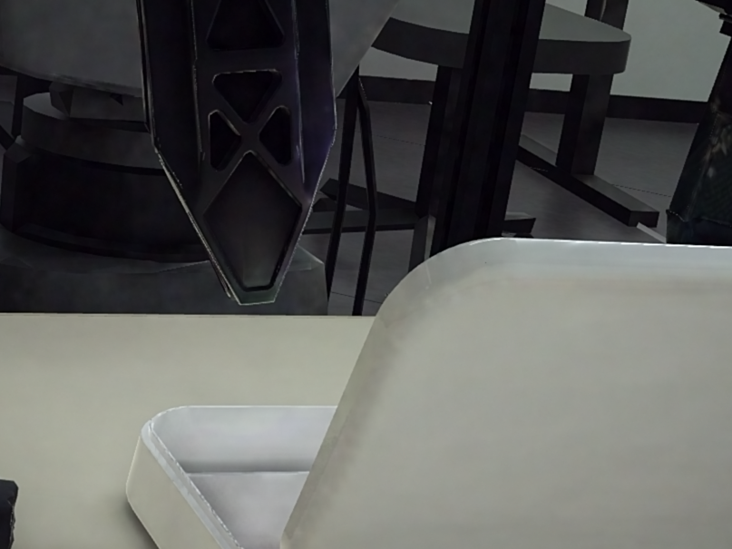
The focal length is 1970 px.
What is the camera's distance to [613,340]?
325mm

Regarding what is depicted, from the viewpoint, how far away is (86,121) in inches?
26.65

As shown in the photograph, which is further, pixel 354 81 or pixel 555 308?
pixel 354 81

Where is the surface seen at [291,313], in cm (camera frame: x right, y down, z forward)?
(-2.6, 1.4, 69.6)

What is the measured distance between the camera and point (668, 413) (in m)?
0.345

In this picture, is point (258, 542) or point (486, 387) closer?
point (486, 387)

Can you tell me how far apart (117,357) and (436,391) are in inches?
8.51

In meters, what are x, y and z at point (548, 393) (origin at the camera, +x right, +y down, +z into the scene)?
(0.031, 0.020, 0.330)

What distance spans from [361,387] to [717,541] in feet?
0.319

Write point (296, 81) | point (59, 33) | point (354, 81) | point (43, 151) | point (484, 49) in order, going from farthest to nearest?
point (484, 49) → point (354, 81) → point (43, 151) → point (59, 33) → point (296, 81)

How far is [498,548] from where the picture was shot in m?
0.360

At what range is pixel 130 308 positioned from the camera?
666mm

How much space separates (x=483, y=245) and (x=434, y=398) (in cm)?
2.9

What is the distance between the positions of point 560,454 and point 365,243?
2.350 ft

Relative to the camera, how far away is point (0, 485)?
0.395 m

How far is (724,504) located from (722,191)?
4.10 inches

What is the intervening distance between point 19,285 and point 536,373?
1.180 feet

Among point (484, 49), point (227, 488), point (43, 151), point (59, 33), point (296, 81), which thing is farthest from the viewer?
point (484, 49)

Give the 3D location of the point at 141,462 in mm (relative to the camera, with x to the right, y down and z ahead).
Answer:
(-48, 40, 424)

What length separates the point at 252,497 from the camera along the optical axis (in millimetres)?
413

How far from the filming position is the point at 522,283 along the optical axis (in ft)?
1.011

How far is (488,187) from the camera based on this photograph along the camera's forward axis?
1.524m

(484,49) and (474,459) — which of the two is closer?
(474,459)
